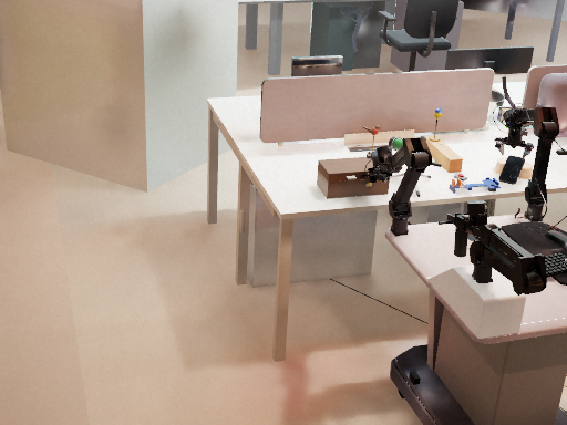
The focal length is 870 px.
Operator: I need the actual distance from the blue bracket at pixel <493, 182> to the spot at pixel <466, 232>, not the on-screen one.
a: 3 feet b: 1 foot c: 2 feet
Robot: a
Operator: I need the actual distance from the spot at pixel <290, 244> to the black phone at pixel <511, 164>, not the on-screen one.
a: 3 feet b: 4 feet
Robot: b
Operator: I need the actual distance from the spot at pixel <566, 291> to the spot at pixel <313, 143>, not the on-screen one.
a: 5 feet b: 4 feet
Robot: a
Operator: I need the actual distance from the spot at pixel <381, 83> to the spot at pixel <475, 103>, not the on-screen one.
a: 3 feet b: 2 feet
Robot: b
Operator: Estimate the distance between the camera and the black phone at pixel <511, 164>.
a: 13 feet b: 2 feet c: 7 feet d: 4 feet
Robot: a
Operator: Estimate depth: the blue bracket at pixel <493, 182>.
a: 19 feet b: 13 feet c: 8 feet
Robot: b
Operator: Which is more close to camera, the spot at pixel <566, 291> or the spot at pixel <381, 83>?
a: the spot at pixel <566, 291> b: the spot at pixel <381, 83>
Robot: a
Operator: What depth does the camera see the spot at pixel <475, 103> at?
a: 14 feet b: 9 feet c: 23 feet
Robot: a
